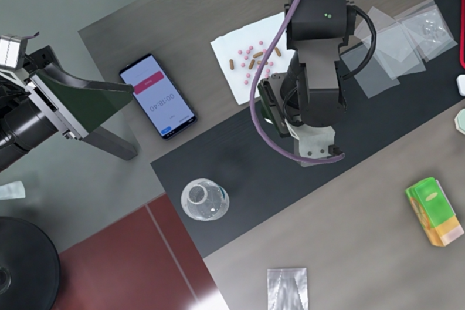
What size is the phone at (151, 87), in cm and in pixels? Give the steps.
Physical span ~ 16.6 cm
Endpoints: (134, 61), (182, 131)
Span in the image = sqrt((182 - 134)**2 + (131 - 61)**2) = 85 px
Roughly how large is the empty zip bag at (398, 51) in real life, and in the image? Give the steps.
Physical span ~ 9.5 cm
Endpoints: (387, 30), (409, 73)
Span in the image = sqrt((409 - 387)**2 + (73 - 30)**2) = 48 px
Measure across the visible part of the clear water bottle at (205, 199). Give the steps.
Physical span ~ 6.3 cm
Endpoints: (205, 179), (205, 220)
Span in the image = 220 - 179 = 41 px
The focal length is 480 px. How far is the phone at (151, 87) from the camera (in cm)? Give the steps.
Depth = focal length * physical span / span in the image = 480 * 16.6 / 85 = 93.7 cm
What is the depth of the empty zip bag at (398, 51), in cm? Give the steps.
Depth = focal length * physical span / span in the image = 480 * 9.5 / 48 = 95.0 cm
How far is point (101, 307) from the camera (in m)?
1.557
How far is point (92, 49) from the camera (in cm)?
93.5
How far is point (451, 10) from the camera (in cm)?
96.0
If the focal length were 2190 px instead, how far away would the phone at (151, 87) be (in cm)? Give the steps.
Depth = focal length * physical span / span in the image = 2190 * 16.6 / 85 = 427.7 cm
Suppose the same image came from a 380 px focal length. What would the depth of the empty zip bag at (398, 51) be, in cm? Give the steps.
Depth = focal length * physical span / span in the image = 380 * 9.5 / 48 = 75.2 cm
